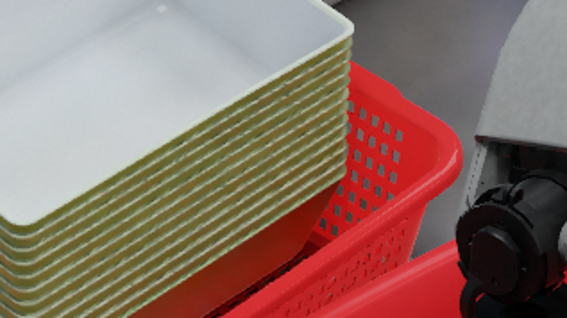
the depth at the surface at 489,22? Answer in metres. A rough figure will do.
=> 2.6
What's the as-the-crow-flies distance from the surface at 177,288 to the surface at 562,197? Answer in metres. A rough figure will do.
=> 0.4
distance from camera to the surface at 403,281? Answer in metres. A rough figure will do.
=> 2.2
